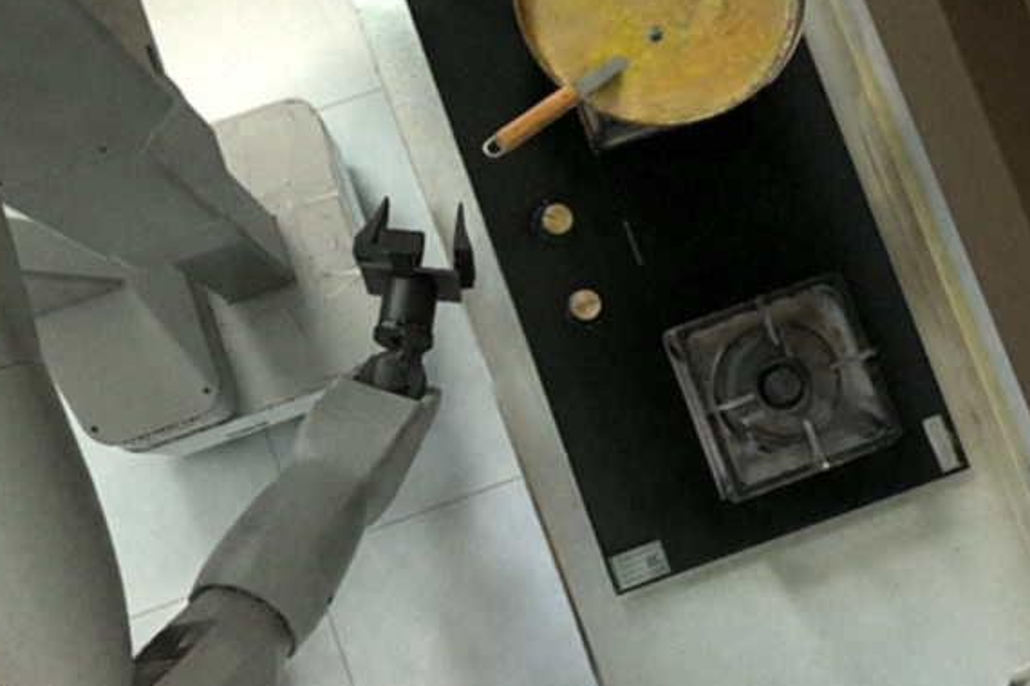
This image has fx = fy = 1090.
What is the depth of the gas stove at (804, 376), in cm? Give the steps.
Real span ≈ 21.2 cm
Endpoints: (703, 415), (878, 349)
Span in pixels = sqrt((878 - 703)^2 + (415 - 349)^2) = 187 px
Distance = focal length * real span / span in pixels = 1090 * 21.2 / 187 = 123.6 cm
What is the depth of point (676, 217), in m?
1.32
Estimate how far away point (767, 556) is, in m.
1.29
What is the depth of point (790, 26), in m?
1.19
